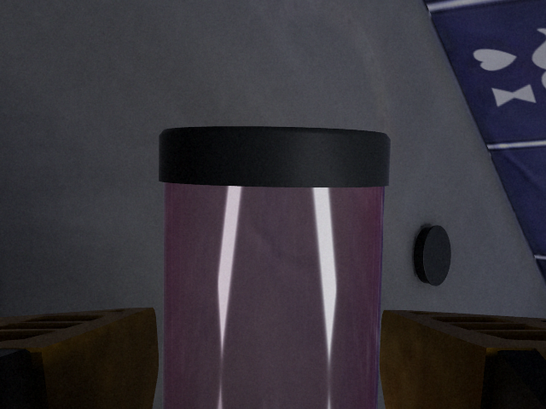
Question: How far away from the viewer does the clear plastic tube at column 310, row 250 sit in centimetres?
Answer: 8.9 centimetres.

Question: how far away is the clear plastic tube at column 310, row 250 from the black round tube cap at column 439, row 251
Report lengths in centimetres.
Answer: 33.3 centimetres.

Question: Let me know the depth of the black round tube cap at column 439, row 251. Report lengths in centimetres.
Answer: 40.2 centimetres.

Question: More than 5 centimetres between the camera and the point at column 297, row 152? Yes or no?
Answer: Yes.

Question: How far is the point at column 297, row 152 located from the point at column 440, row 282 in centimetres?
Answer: 34.2 centimetres.

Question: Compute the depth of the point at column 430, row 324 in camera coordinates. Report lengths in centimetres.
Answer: 8.3 centimetres.

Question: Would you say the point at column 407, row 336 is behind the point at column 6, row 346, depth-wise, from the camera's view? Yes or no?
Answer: Yes.

